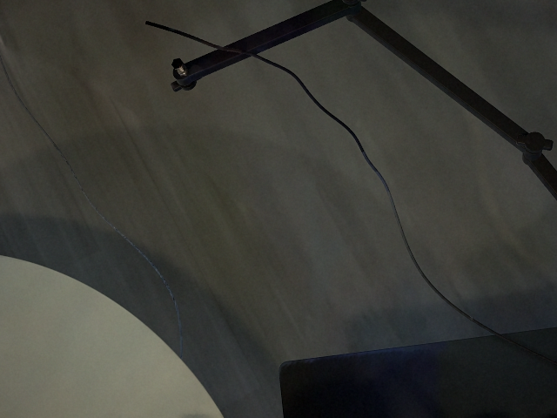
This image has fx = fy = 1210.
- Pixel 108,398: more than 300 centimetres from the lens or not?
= No.
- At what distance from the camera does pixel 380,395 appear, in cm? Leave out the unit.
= 176
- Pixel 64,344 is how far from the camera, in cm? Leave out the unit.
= 193
